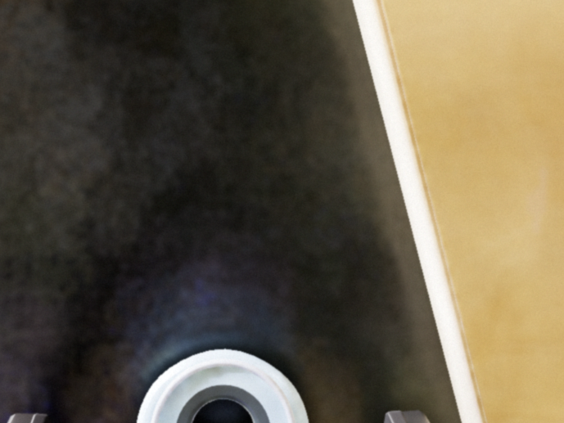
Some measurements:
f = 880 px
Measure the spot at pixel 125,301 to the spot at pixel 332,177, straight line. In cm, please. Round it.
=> 5 cm
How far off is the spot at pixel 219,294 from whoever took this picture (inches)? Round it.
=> 7 in
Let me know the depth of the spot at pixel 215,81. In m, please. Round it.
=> 0.16 m
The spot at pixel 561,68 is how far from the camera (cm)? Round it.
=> 15 cm
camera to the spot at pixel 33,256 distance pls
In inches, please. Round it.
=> 6 in
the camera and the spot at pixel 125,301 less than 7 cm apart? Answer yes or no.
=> no
